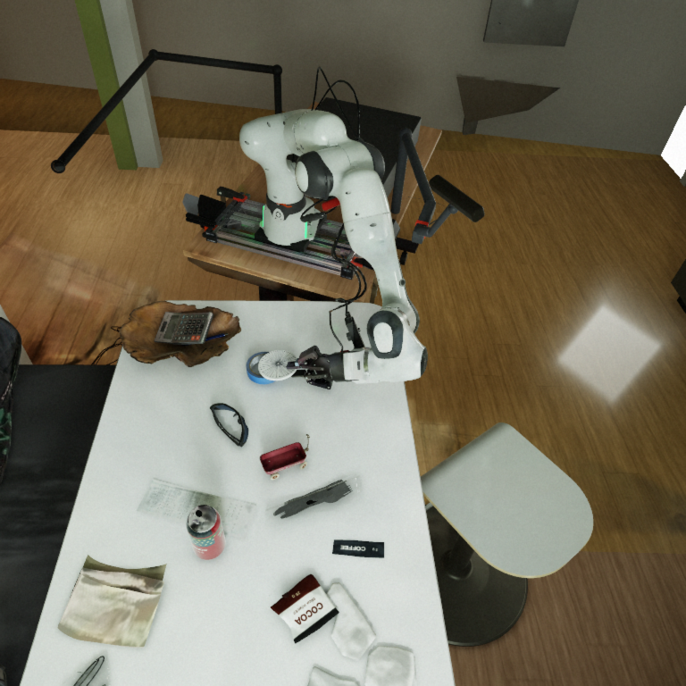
Operator: distance from camera to the beige wrapper at [94, 598]?
A. 2.13 m
B. 1.07 m
Robot: B. 1.07 m
Operator: depth of point [354, 227]
A. 2.04 m
B. 1.26 m
C. 3.31 m
Robot: B. 1.26 m
Operator: Who's closer to the camera, the long receipt at [239, 521] or the brown wavy bowl at [137, 336]?
A. the long receipt
B. the brown wavy bowl
Robot: A. the long receipt
Operator: distance from camera to point [44, 432]?
A. 0.73 m
B. 1.59 m
Robot: B. 1.59 m
Operator: what's the real distance the beige wrapper at [94, 598] to the brown wavy bowl at [137, 336]
A. 0.41 m
B. 0.68 m
Robot: B. 0.68 m
Operator: whether point [376, 228] is farther from the viewer than point [256, 292]
A. Yes
B. No
Robot: B. No
Operator: Identify the one closer to the camera: point [363, 194] or point [386, 405].
A. point [386, 405]
B. point [363, 194]
Robot: B. point [363, 194]
